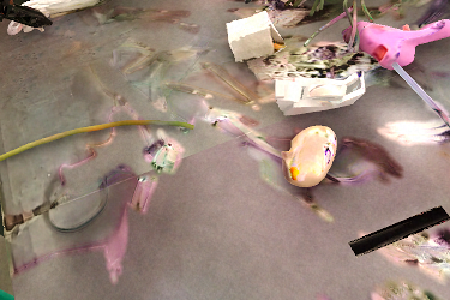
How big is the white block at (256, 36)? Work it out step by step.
Real span ≈ 6.7 cm
Edges: (229, 45), (276, 30)
Span in the image = √((276 − 229)² + (45 − 30)²) = 49 px
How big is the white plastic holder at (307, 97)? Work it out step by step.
Real span ≈ 10.8 cm
Edges: (275, 98), (364, 89)
Span in the image = √((364 − 275)² + (98 − 89)²) = 89 px
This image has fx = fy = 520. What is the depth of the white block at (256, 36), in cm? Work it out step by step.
Distance = focal length × real span ÷ span in the image = 520 × 6.7 ÷ 49 = 71.1 cm
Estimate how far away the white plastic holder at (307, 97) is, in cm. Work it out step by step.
Distance = focal length × real span ÷ span in the image = 520 × 10.8 ÷ 89 = 63.1 cm
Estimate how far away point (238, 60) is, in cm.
74.6
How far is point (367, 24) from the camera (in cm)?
70.8
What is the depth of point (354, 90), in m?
0.65
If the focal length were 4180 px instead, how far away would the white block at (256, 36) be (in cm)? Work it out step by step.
Distance = focal length × real span ÷ span in the image = 4180 × 6.7 ÷ 49 = 571.6 cm
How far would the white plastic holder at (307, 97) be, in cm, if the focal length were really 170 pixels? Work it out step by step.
Distance = focal length × real span ÷ span in the image = 170 × 10.8 ÷ 89 = 20.6 cm
